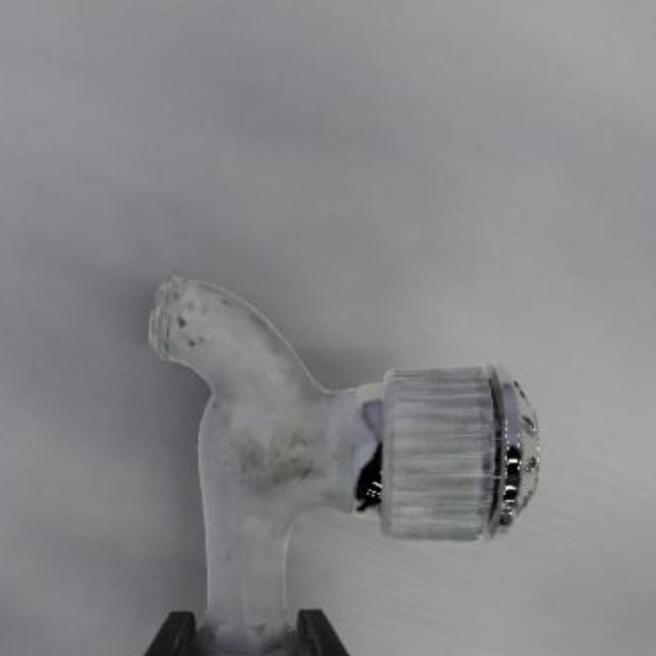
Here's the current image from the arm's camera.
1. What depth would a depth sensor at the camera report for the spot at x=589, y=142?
19.1 centimeters
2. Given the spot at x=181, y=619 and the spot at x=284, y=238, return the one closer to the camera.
The spot at x=181, y=619
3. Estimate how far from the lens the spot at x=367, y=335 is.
18.4 centimeters
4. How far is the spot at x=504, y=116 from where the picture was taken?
18.8 centimeters
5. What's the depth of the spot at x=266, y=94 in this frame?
18.2 centimeters
